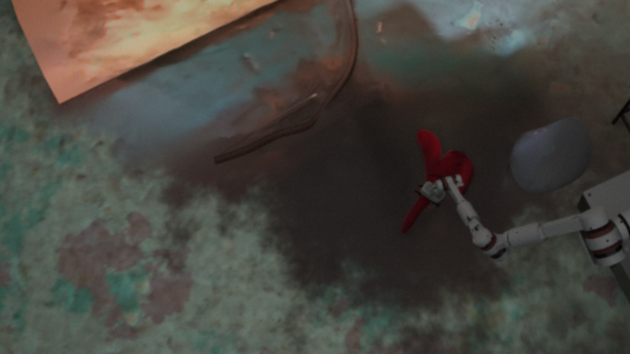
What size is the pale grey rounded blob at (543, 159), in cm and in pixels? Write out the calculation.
True span ≈ 33.4 cm
Opposite edges: (511, 171), (591, 143)
Apparent span = √((591 - 511)² + (171 - 143)²) = 85 px
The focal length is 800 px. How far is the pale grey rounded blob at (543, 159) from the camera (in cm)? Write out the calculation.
Depth = focal length × true span / apparent span = 800 × 33.4 / 85 = 314.4 cm
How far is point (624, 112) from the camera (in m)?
3.173
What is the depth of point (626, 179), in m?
2.851
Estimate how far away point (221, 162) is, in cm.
349.0
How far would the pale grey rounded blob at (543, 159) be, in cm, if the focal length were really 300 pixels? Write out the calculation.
Depth = focal length × true span / apparent span = 300 × 33.4 / 85 = 117.9 cm
